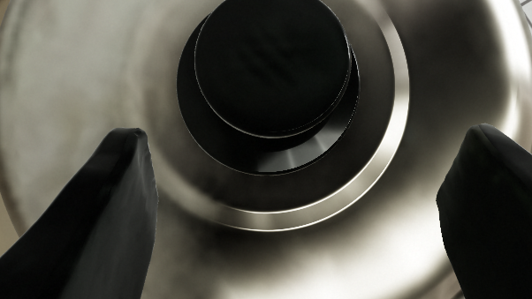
Q1. camera to the surface at (322, 293) distance pls
A1. 13.4 cm

Q2. Exercise: find the lateral displacement from the fingertips to the surface at (322, 293).
A2. 1.2 cm to the right

Q3. How far does the TCP still need to travel forward to reach the level of the surface at (29, 213)?
A3. 2.8 cm

Q4. Looking down from my wrist, is the surface at (29, 213) off to my left? Answer yes or no.
A4. Yes

